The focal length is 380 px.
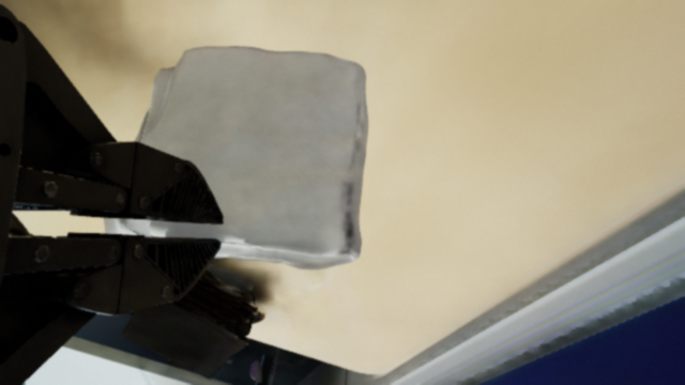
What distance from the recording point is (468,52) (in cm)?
35.6

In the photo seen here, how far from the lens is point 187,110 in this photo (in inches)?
10.22

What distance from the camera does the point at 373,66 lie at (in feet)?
1.234

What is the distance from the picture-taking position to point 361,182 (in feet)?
0.744

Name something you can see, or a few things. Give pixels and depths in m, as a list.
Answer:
- folded black towel [174,341]: 0.640 m
- cloth [246,285]: 0.669 m

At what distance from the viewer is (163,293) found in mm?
141

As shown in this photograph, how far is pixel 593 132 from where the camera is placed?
0.397 m

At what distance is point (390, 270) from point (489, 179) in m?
0.228

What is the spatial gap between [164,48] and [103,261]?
34.3cm

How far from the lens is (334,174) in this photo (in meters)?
0.225

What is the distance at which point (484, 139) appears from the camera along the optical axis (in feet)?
1.374

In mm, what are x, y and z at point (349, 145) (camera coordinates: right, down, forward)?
(4, -29, 239)

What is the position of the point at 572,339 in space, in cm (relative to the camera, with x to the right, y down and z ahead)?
(33.6, 21.5, 55.7)

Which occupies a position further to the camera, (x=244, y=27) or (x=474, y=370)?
(x=474, y=370)

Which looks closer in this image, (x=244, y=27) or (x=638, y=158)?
(x=244, y=27)

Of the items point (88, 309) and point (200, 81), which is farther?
point (200, 81)

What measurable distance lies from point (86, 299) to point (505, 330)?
61.8 centimetres

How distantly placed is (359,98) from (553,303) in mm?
449
